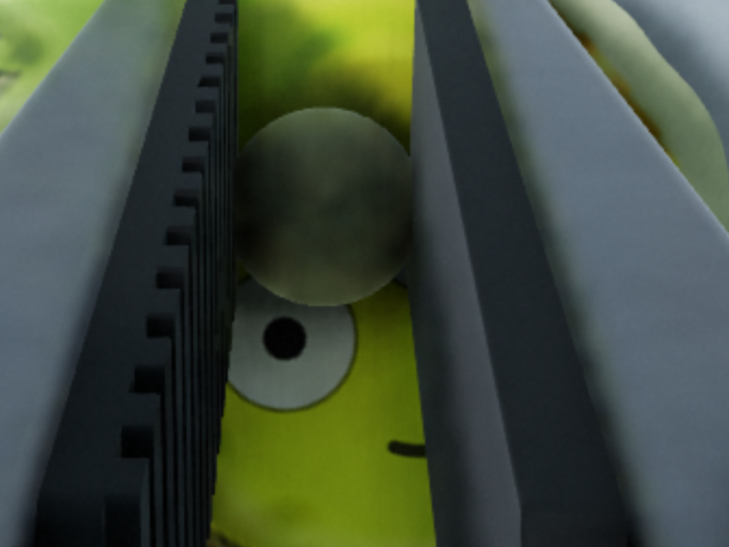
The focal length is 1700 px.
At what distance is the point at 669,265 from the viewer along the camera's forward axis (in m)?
0.065

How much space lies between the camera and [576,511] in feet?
0.165

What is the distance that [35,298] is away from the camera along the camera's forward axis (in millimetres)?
61

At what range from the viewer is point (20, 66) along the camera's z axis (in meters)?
0.115

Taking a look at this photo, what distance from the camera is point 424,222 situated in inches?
3.79

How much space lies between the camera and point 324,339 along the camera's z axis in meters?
0.116

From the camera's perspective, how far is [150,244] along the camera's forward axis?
0.222 ft

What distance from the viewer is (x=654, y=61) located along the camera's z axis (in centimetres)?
11.6

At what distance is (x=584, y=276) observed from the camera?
0.210ft
